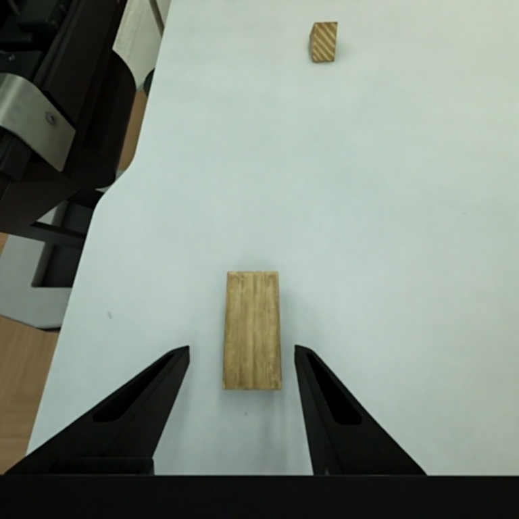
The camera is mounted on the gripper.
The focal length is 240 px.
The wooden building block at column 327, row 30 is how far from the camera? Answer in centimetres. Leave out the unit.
25.5

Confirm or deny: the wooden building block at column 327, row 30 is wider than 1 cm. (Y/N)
Y

